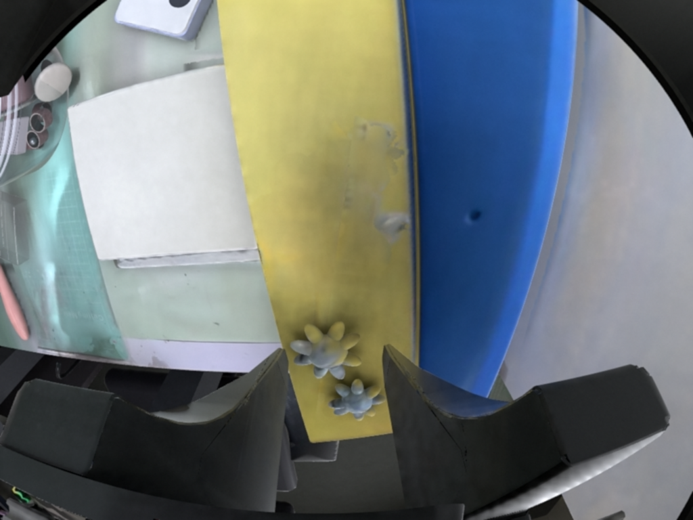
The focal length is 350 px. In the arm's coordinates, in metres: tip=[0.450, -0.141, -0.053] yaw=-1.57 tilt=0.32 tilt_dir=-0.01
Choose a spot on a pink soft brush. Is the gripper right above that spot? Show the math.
Pink soft brush: at (20, 329)
Spot straight below the gripper: (333, 338)
Offset right in the image ≈ -0.294 m
Offset up in the image ≈ -0.052 m (measured parallel to the ground, though from here the point appears above the landing spot)
Image right, in the arm's axes = (cos(yaw), sin(yaw)) = (cos(-1.57), sin(-1.57)) = (0.001, -1.000)
Image up, in the arm's axes = (-sin(yaw), cos(yaw)) = (1.000, 0.001)
Move = offset right × image right + offset up × image up = -0.294 × (0.001, -1.000) + (-0.052) × (1.000, 0.001) = (-0.052, 0.294) m
New position = tip + move = (0.450, -0.141) + (-0.052, 0.294) = (0.398, 0.153) m
Distance to move = √((-0.052)² + 0.294²) = 0.299 m
Lined up (within 0.02 m)? 0.299 ≥ 0.02, so no
